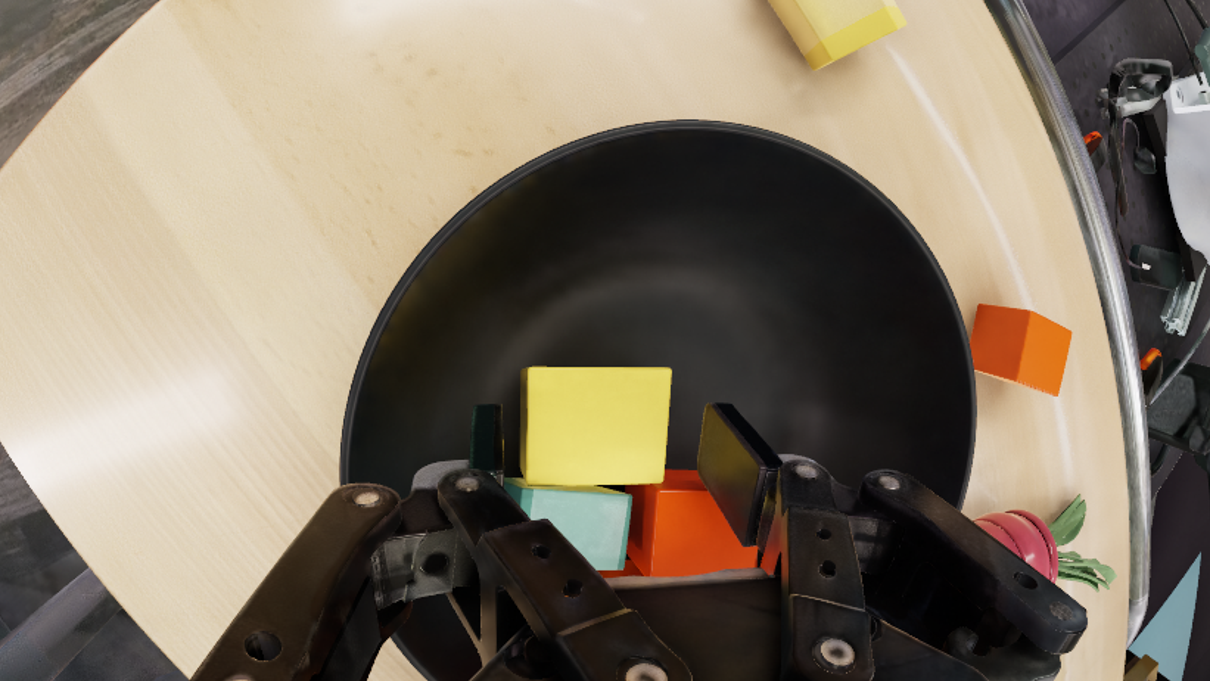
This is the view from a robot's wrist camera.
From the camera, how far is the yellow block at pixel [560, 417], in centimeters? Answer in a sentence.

The camera sees the yellow block at pixel [560, 417] at a depth of 16.0 cm.

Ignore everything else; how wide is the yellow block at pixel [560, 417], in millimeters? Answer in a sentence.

The estimated width of the yellow block at pixel [560, 417] is 40 mm.

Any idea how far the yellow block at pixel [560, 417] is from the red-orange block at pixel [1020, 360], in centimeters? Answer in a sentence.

The direct distance between the yellow block at pixel [560, 417] and the red-orange block at pixel [1020, 360] works out to 17.5 cm.

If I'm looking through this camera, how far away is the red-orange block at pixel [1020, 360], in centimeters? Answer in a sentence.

The red-orange block at pixel [1020, 360] appears at a camera distance of 17.3 cm.

